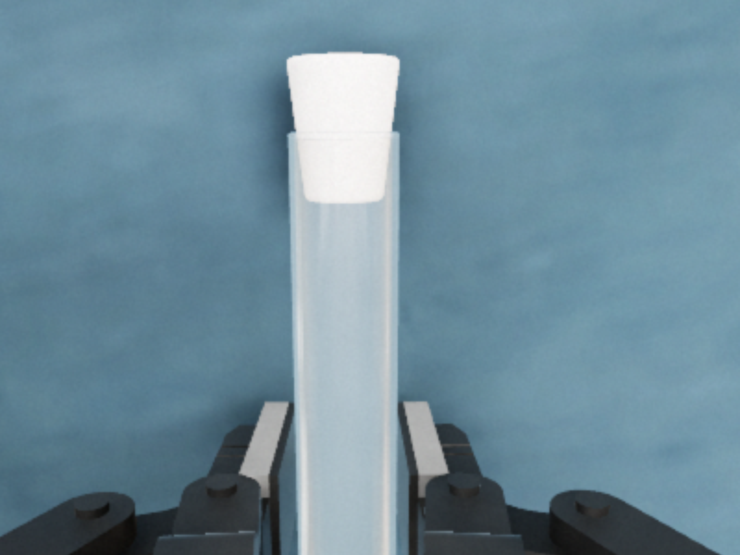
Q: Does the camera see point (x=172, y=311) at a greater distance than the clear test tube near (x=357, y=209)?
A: yes
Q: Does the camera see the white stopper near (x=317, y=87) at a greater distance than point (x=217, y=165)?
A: no
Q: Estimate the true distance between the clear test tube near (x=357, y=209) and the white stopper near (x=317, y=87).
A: about 2.2 centimeters
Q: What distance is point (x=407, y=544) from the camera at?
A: about 12.5 centimeters
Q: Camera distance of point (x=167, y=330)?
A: about 16.0 centimeters
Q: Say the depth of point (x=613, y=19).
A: about 14.8 centimeters
